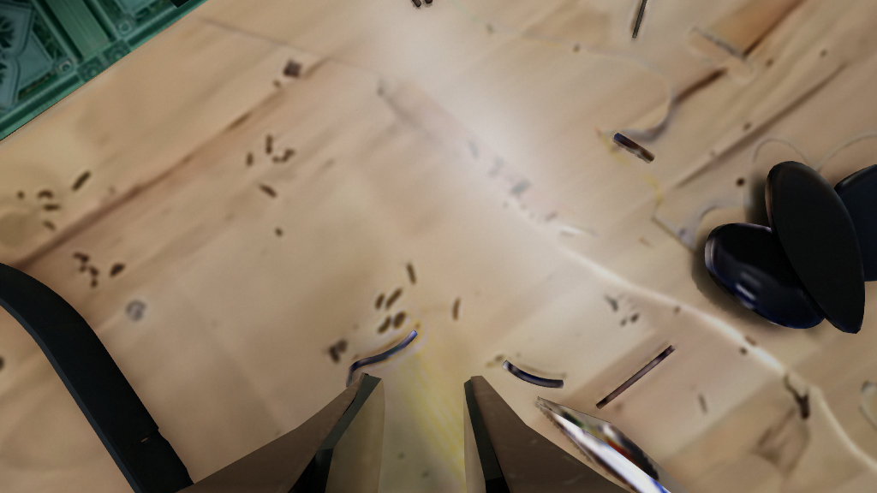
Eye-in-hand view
### Compute the distance along the gripper's forward axis from the finger tips to the black leather belt.
(A) 60 mm
(B) 15 mm
(C) 121 mm
(D) 30 mm
D

### Compute the distance along the gripper's forward axis from the finger tips to the thin dark brown strip seen at (660, 357).
(A) 213 mm
(B) 458 mm
(C) 46 mm
(D) 99 mm
C

### Compute the distance along the gripper's forward axis from the finger tips to the black oval disc seen at (796, 197).
(A) 21 mm
(B) 11 mm
(C) 74 mm
(D) 39 mm
C

### Compute the distance along the gripper's forward axis from the finger tips to the point at (733, 258).
(A) 122 mm
(B) 62 mm
B

### Compute the distance along the gripper's forward axis from the finger tips to the point at (848, 197).
(A) 150 mm
(B) 75 mm
B

### Compute the distance along the gripper's forward axis from the finger tips to the point at (814, 195).
(A) 23 mm
(B) 50 mm
(C) 34 mm
(D) 73 mm
D

### left or right to line up w/ the black leather belt?
(A) left
(B) right
A

### To grab the black oval disc seen at (796, 197), do I steer left or right?
(A) right
(B) left
A

